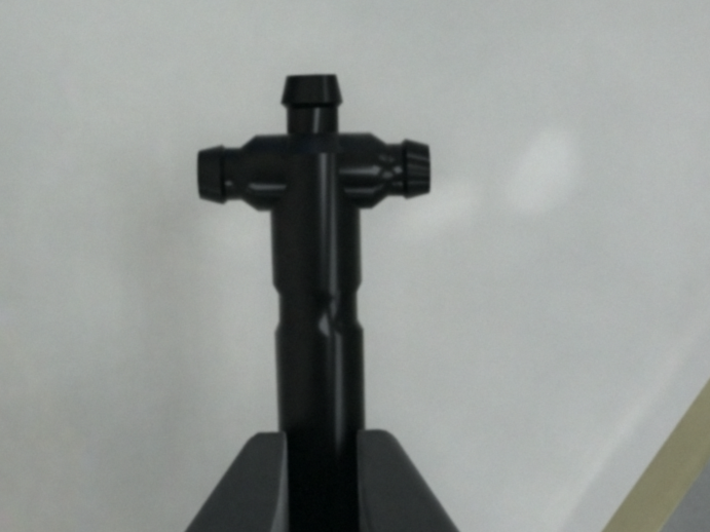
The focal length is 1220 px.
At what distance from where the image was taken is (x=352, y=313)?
0.11m

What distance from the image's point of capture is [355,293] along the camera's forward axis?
4.39 inches

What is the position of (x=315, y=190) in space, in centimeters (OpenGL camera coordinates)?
(-0.3, 0.7, -10.7)

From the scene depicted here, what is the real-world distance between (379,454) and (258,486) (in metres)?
0.01

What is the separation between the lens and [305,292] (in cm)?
10.9

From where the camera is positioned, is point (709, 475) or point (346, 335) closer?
point (346, 335)

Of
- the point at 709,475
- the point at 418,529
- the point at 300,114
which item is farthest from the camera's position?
the point at 709,475

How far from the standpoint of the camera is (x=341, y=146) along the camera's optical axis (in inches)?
4.27

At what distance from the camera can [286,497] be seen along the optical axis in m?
0.11

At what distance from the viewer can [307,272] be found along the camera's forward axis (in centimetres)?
10.8

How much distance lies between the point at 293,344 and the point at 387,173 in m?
0.02

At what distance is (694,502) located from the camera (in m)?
0.93

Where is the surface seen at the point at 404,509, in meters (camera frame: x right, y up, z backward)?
(0.004, -0.018, -0.092)

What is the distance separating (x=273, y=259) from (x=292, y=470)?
0.77 inches

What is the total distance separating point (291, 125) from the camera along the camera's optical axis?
109 mm

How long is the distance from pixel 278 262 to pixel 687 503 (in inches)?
34.63

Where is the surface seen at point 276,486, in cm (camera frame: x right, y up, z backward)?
(-0.6, -1.8, -9.7)

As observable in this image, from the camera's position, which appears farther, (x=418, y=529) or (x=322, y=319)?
(x=322, y=319)

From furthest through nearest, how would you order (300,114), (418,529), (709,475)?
1. (709,475)
2. (300,114)
3. (418,529)

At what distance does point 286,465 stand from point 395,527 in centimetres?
2.4

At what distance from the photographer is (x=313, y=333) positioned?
10.9cm

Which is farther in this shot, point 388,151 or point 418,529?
point 388,151
